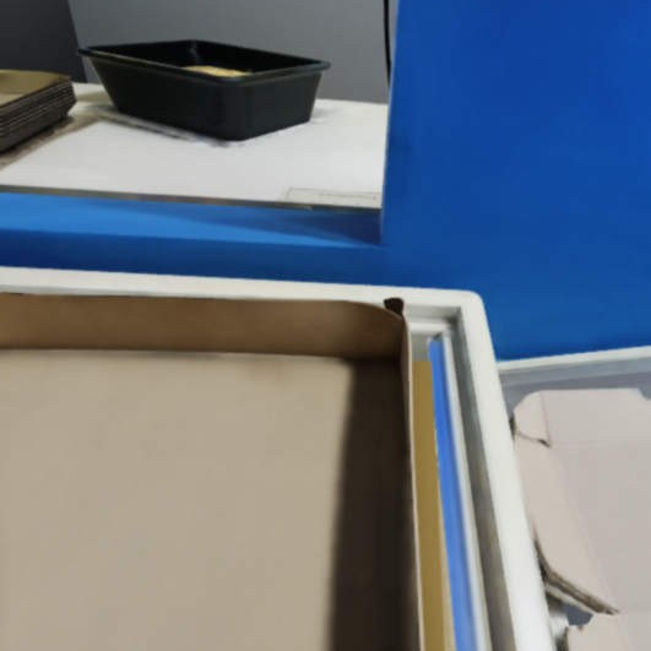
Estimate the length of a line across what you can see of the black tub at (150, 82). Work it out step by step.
Actual size ≈ 39.9 cm
Edges: (93, 69), (313, 107)
Size in the image = √((313 - 93)² + (107 - 69)²) = 223 px
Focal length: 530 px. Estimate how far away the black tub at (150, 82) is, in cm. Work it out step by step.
Distance from the camera = focal length × actual size / size in the image = 530 × 39.9 / 223 = 94.8 cm
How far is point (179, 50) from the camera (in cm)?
113.1
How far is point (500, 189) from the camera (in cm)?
54.2
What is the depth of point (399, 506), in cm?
26.5
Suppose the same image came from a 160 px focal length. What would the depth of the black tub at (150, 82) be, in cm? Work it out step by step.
Distance from the camera = focal length × actual size / size in the image = 160 × 39.9 / 223 = 28.6 cm
